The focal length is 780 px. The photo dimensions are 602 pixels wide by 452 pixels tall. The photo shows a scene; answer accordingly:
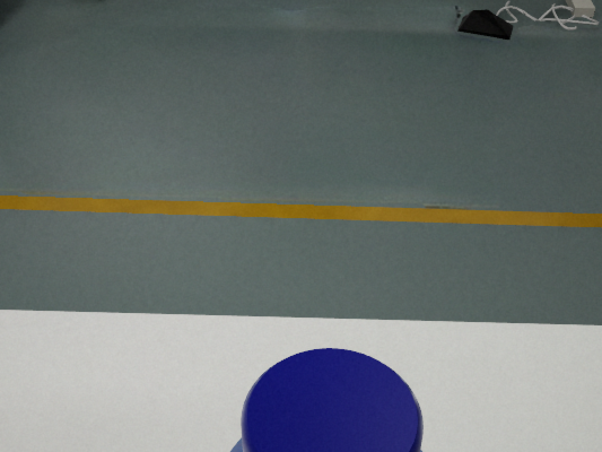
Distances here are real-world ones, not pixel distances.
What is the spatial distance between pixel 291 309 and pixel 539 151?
85.2cm

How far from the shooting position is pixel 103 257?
5.575 feet

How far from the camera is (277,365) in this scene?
7.28 inches

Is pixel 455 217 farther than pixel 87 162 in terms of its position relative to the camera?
No

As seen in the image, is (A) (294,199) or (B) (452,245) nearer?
(B) (452,245)

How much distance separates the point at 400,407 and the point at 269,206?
5.470 feet

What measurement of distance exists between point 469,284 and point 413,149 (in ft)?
1.65

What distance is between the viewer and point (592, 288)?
1633 millimetres

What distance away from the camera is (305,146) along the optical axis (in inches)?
80.02

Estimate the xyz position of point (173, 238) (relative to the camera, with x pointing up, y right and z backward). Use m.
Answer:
(-0.029, -0.285, -1.747)

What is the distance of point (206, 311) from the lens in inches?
62.06

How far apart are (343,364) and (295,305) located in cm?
141.1

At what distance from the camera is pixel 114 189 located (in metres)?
1.89

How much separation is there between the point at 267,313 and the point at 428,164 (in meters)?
0.65

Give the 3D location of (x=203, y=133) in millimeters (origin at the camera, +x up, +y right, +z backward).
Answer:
(245, -258, -2074)

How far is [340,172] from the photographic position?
6.382ft

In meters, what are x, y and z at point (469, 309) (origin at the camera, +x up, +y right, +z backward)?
(-0.169, 0.342, -1.585)

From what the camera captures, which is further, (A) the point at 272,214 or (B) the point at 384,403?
(A) the point at 272,214

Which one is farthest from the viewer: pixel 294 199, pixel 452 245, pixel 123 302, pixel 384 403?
pixel 294 199

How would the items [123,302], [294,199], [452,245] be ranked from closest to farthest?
[123,302] → [452,245] → [294,199]

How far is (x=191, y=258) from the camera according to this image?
169.8 cm

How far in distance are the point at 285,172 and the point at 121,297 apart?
550 mm

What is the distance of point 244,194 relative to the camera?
187.2 cm
